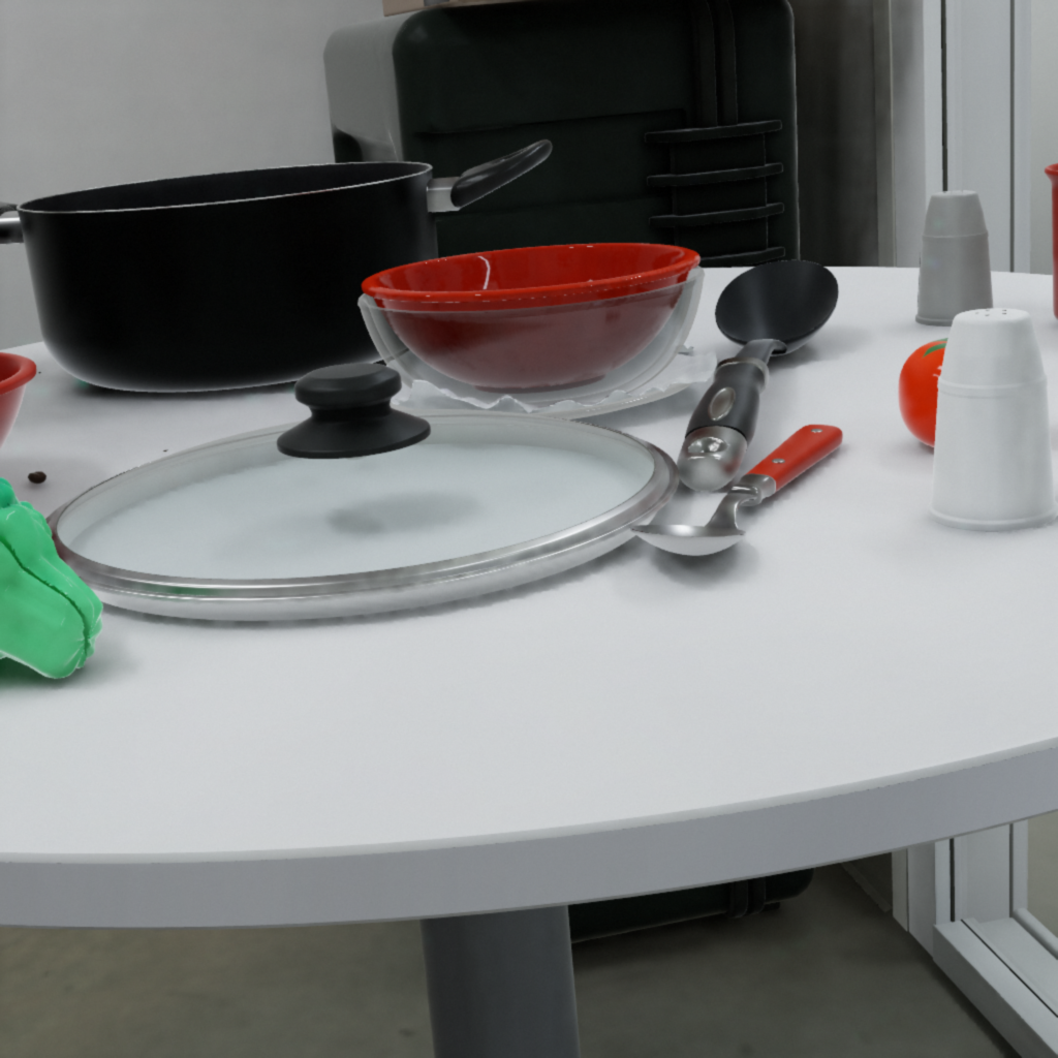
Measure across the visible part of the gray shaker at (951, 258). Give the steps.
Real size ≈ 3.8 cm
Opposite edges: (919, 258), (989, 258)
Size in pixels = 989 - 919 = 70 px
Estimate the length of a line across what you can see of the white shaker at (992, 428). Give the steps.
Real size ≈ 7.6 cm
Opposite edges: (992, 309), (992, 532)
Size in pixels = 532 - 309 = 223 px
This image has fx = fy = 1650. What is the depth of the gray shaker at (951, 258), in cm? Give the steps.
Depth = focal length · real size / size in pixels = 1650 · 3.8 / 70 = 89.6 cm
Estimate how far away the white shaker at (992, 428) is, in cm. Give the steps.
Depth = focal length · real size / size in pixels = 1650 · 7.6 / 223 = 56.2 cm
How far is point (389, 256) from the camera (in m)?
0.925
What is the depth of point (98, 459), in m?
0.787
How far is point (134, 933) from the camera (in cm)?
176.4
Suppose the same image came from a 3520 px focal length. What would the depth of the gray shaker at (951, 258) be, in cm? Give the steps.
Depth = focal length · real size / size in pixels = 3520 · 3.8 / 70 = 191.1 cm
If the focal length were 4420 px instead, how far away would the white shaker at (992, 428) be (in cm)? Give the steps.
Depth = focal length · real size / size in pixels = 4420 · 7.6 / 223 = 150.6 cm
